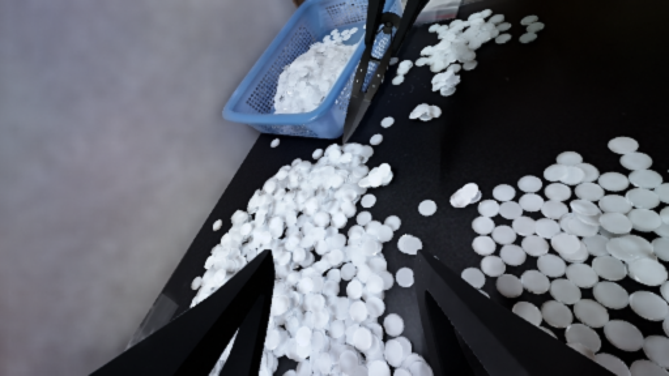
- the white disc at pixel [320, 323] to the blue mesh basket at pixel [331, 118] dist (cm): 21.5
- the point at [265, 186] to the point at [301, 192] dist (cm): 5.8
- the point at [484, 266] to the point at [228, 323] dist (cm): 19.3
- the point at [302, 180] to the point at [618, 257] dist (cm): 27.1
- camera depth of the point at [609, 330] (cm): 15.8
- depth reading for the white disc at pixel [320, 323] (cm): 22.9
